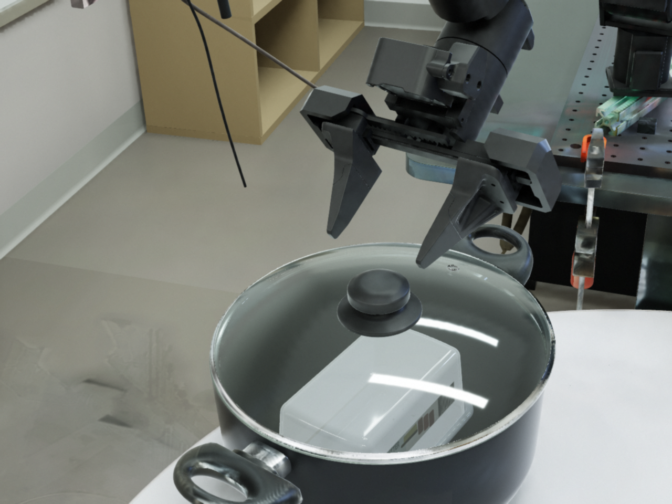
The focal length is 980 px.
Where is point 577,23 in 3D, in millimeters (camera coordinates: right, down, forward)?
(330, -312, 1345)

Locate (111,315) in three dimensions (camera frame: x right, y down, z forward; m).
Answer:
(-0.504, 0.143, 2.213)

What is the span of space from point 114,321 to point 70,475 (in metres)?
0.479

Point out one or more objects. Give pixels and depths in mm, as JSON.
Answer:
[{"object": "glass lid", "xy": [312, 366], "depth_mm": 664}]

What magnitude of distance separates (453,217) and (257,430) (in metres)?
0.189

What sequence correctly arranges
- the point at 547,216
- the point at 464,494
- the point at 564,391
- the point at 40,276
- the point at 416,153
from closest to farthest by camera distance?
1. the point at 464,494
2. the point at 416,153
3. the point at 564,391
4. the point at 547,216
5. the point at 40,276

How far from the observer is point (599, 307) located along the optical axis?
218.3 centimetres

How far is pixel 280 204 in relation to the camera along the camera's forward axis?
8.644 ft

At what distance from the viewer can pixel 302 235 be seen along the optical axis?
248.9cm

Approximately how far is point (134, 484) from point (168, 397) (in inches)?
9.43

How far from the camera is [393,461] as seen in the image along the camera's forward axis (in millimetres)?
612

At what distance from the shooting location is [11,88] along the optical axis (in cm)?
240.0

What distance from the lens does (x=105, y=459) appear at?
1.817 metres

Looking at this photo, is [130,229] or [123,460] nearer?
[123,460]

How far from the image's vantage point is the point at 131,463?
180.6 cm

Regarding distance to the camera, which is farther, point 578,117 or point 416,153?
point 578,117

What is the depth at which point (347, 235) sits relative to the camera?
2.483 metres

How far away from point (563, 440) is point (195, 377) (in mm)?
1324
